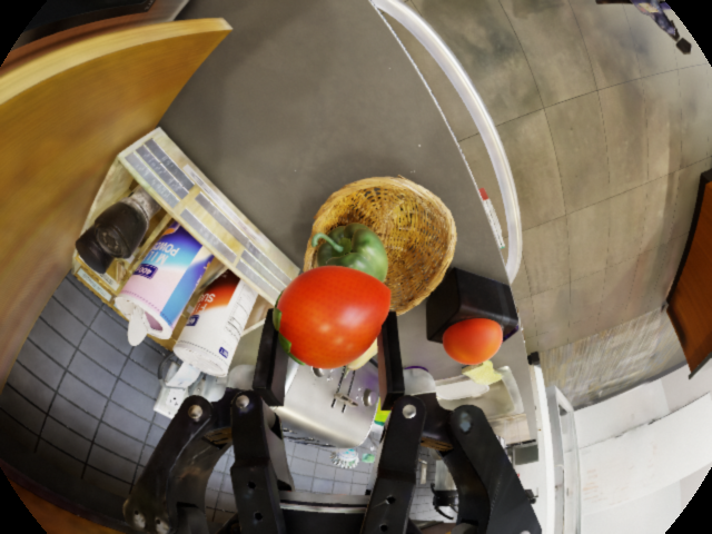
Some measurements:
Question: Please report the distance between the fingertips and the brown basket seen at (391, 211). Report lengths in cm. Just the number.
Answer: 22.5

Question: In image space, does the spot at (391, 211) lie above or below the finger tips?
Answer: above

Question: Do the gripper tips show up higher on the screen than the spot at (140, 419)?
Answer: yes

